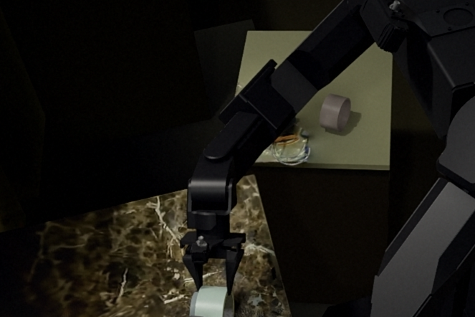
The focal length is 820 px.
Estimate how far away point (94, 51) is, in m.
2.633
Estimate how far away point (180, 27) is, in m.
2.630
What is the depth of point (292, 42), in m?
2.235
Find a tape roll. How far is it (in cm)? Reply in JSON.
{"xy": [337, 121], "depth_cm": 195.6}
